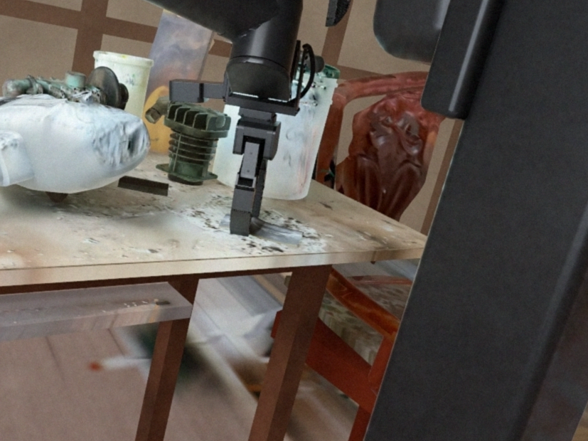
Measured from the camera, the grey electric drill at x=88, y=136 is 74.0 centimeters away.
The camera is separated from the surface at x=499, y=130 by 64.8 centimeters.
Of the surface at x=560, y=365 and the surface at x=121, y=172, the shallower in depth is the surface at x=560, y=365.
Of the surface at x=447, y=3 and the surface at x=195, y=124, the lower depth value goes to the surface at x=447, y=3.
